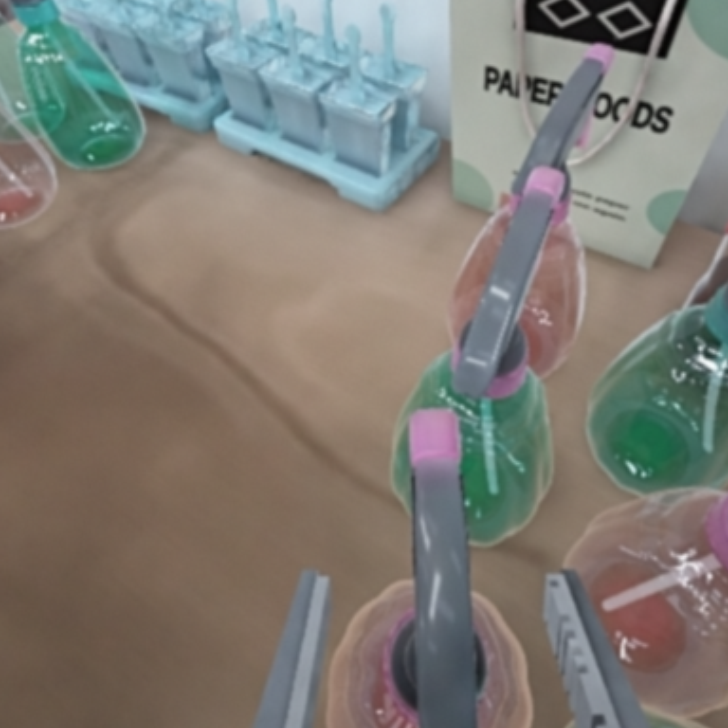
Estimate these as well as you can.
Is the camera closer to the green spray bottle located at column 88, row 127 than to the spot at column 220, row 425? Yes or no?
No
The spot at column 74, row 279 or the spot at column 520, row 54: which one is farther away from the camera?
The spot at column 74, row 279 is deeper.
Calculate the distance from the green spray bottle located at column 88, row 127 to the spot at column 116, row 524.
Best guess: 34 cm.
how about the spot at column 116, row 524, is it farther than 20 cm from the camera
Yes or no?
Yes
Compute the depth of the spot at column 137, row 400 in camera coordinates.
The camera is 39 cm from the spot at column 137, row 400.
